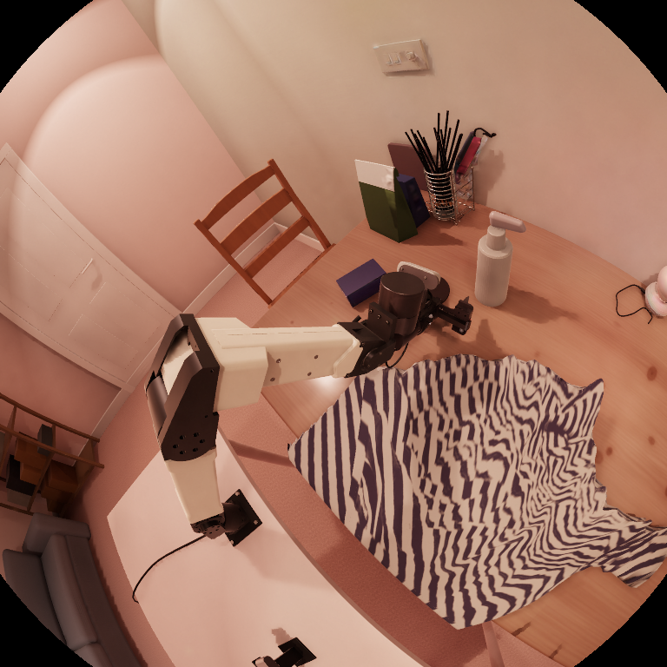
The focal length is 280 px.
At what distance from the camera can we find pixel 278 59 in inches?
25.48

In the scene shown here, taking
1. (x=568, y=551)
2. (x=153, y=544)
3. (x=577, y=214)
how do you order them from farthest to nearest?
(x=153, y=544)
(x=577, y=214)
(x=568, y=551)

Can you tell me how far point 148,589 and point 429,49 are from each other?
1490 millimetres

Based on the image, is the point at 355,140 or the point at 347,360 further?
the point at 355,140

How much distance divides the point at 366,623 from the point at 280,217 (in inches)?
90.27

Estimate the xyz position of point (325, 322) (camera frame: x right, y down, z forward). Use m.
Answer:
(-0.019, -0.025, 0.659)

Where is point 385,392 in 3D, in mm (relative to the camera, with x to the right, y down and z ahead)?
(95, 109, 505)

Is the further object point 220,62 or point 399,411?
point 220,62

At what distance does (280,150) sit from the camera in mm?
1207

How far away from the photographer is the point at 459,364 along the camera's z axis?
0.478 metres

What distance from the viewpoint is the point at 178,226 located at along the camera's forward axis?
1.732 meters

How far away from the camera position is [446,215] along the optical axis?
67.8 centimetres

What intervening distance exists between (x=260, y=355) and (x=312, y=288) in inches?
20.00

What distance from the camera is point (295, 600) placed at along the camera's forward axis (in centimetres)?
34.7

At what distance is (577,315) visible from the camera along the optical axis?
43.1cm

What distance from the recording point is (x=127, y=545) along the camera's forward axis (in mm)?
502

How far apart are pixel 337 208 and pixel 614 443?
1400 mm

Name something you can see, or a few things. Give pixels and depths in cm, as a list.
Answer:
- chair (235, 240): 104.6 cm
- pale pump bottle (490, 286): 47.4 cm
- small dark blue box (360, 281): 62.3 cm
